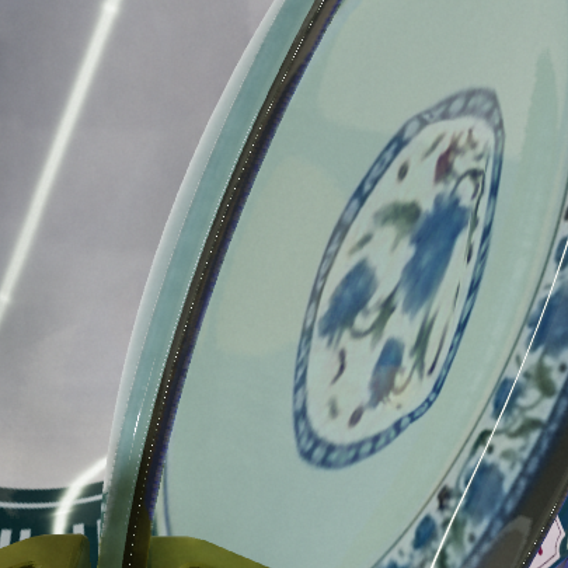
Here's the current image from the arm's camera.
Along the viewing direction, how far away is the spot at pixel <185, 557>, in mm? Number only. 89
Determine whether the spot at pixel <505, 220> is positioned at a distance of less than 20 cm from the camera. Yes
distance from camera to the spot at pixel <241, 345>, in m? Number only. 0.117
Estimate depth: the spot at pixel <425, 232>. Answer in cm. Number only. 14.8
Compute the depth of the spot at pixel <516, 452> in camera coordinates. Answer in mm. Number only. 200
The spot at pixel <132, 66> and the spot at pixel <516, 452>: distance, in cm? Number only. 10.0
